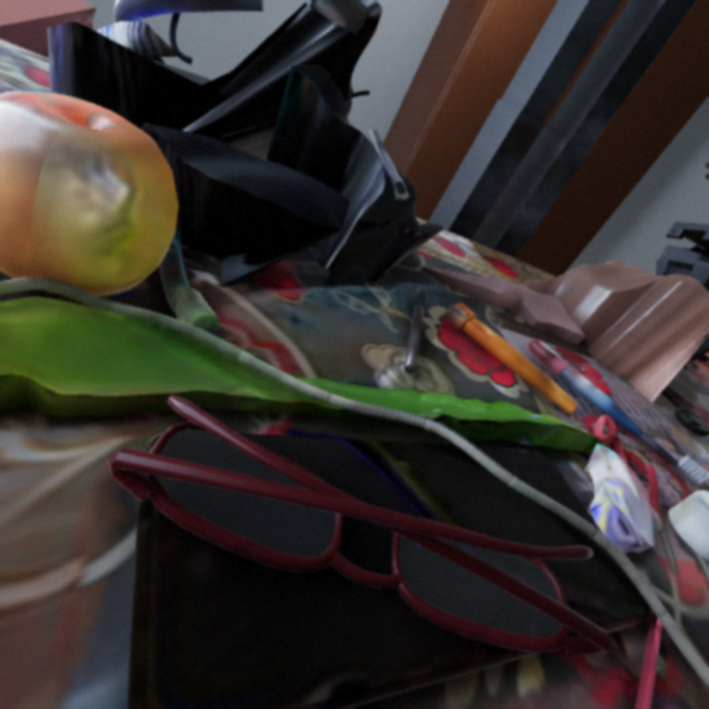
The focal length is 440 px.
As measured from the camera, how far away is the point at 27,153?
0.125 m

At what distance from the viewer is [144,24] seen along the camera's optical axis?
9.89 inches

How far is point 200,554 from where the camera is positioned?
0.104 meters

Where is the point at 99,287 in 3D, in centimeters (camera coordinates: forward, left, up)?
(15.4, 8.8, 2.3)

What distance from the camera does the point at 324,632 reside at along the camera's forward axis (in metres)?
0.103

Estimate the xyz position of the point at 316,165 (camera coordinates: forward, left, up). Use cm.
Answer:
(26.2, 2.2, 11.1)

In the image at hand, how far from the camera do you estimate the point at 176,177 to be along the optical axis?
21.0cm

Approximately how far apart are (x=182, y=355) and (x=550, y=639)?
5.51 inches

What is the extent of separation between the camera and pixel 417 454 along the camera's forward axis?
0.541 feet

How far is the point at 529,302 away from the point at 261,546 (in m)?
0.330

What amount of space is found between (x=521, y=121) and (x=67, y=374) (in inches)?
26.24

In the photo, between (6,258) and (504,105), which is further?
(504,105)

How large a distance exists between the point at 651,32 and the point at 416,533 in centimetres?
75.3

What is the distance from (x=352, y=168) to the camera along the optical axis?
0.264 m

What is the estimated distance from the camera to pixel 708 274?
14.24 inches

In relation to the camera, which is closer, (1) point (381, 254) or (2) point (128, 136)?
(2) point (128, 136)

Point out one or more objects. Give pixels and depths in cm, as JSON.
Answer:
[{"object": "dark red eyeglasses", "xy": [485, 569], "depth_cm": 10.8}, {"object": "crumpled white wrapper", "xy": [629, 522], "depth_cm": 18.8}, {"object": "grey-green cable", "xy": [68, 290], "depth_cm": 14.7}]

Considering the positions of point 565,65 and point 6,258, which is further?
point 565,65
